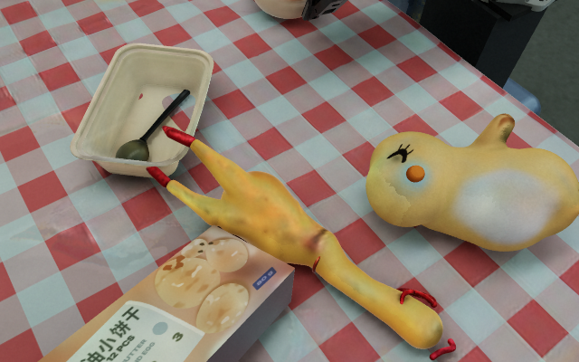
How far into the scene is the spoon @ (135, 146), counting from the camera? Use meters. Round it. Just the number.
0.52
What's the front-to-back distance from the yellow plush toy @ (545, 195) to the spot at (373, 109), relative to the camera? Use meters. Round it. Just the number.
0.18
What distance separates the rubber chicken @ (257, 196) from the yellow plush toy @ (545, 195)? Use meters. Round it. Just the number.
0.25
